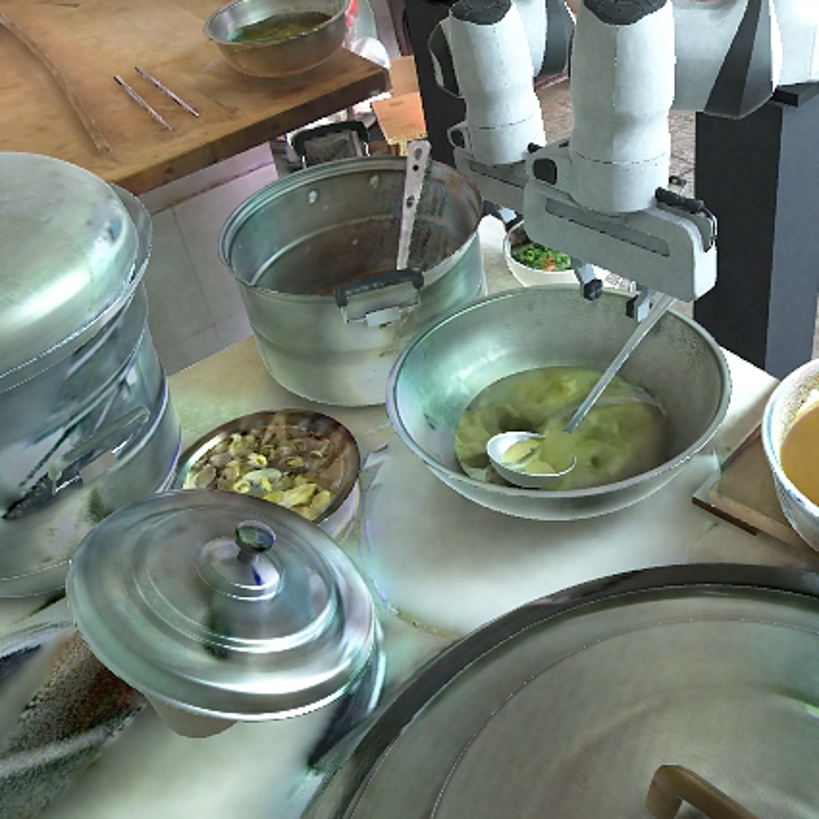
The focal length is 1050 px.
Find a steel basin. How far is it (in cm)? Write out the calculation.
Pixel: (259, 29)
Opposite edges: (215, 42), (346, 20)
Size in pixels = √((346 - 215)² + (42 - 20)²) = 133 px
Real size ≈ 19.6 cm
Distance = focal length · real size / size in pixels = 1050 · 19.6 / 133 = 154.7 cm
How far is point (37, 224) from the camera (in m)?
0.85
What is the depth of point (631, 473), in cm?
100.2
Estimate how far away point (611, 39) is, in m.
0.83
